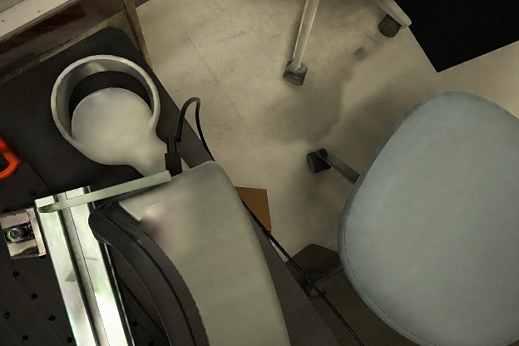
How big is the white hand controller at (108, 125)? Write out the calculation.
True size ~ 9.9 cm
Endpoints: (98, 55), (114, 164)
Apparent size = sqrt((114 - 98)**2 + (164 - 55)**2) = 110 px
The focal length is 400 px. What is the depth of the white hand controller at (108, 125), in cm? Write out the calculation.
Distance from the camera = focal length * true size / apparent size = 400 * 9.9 / 110 = 36.0 cm
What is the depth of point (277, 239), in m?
1.124
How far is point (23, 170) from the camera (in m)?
0.358
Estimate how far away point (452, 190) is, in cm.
75.1
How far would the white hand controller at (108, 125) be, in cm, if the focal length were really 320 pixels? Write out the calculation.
Distance from the camera = focal length * true size / apparent size = 320 * 9.9 / 110 = 28.8 cm
